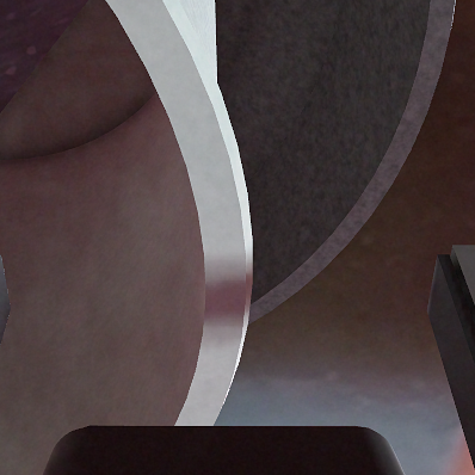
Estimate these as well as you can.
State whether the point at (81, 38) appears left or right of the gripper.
left
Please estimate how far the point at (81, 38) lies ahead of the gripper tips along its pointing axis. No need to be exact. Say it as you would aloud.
nineteen centimetres
